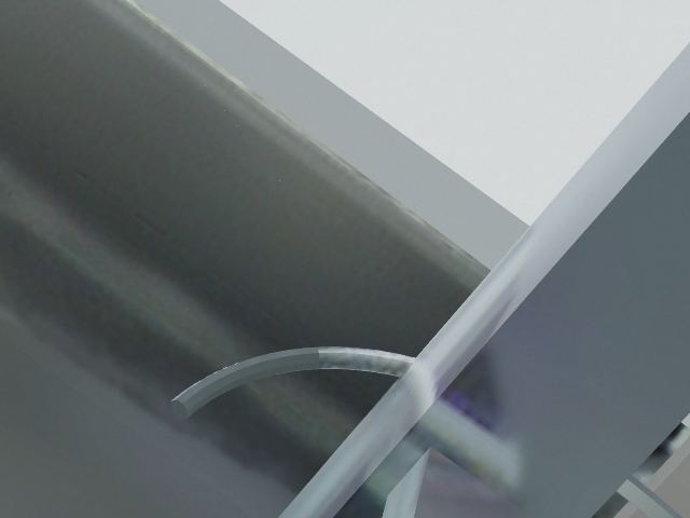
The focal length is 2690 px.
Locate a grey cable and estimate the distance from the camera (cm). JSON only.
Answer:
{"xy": [278, 363], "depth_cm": 57.4}

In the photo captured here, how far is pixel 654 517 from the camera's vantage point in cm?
57.0

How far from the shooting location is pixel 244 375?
0.57m

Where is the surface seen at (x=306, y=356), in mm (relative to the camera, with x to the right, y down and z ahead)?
(-8, 21, 575)

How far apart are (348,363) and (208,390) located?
3.2cm

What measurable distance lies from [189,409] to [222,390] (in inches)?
0.40

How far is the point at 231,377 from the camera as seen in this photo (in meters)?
0.57

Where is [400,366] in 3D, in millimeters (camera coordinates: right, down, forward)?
(12, 23, 577)

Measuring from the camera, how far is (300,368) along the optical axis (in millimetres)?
576

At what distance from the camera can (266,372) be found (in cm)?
57.3

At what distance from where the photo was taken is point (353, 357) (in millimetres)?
577

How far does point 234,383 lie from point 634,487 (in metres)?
0.09

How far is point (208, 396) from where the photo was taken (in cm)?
56.6

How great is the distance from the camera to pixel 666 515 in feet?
1.87
